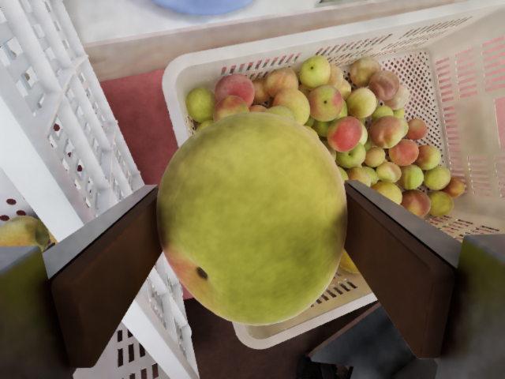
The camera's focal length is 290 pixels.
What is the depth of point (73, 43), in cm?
31.4
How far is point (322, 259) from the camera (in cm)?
6.3
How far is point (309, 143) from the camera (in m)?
0.063
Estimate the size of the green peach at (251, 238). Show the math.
True span ≈ 4.9 cm
Edge pixels: (251, 112), (251, 325)
Span in the image = 325 - 112 = 213 px
